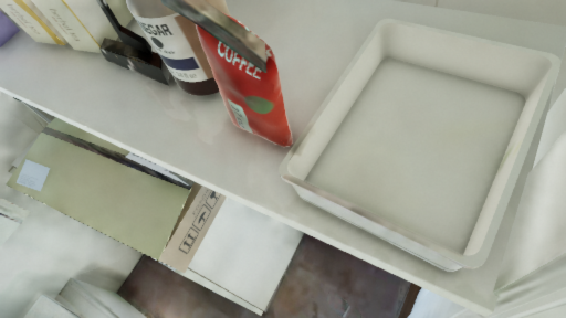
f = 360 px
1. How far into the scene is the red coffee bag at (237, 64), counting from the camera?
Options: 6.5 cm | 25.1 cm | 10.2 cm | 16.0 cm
25.1 cm
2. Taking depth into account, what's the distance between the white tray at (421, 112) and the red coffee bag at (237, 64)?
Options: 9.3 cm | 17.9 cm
17.9 cm
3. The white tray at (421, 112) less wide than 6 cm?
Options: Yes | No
No
